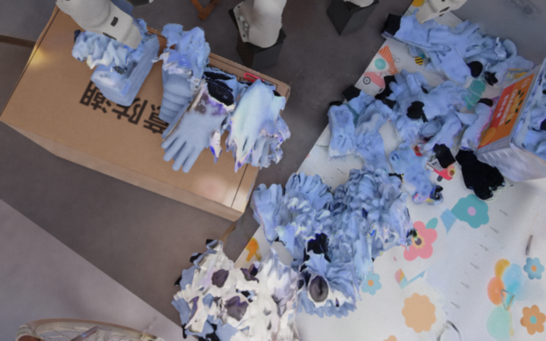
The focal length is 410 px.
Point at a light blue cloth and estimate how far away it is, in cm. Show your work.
Pixel: (397, 158)
Edge pixels: (400, 143), (431, 205)
Span in pixels = sqrt((431 - 400)**2 + (205 - 143)**2) = 69 px
Actual span ~ 31.5 cm
Distance = focal length * actual span / span in pixels = 410 * 31.5 / 69 = 187.2 cm
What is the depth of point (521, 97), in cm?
183.4
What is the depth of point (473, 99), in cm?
200.8
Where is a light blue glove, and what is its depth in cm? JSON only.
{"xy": [99, 51], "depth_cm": 104.2}
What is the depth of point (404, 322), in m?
1.766
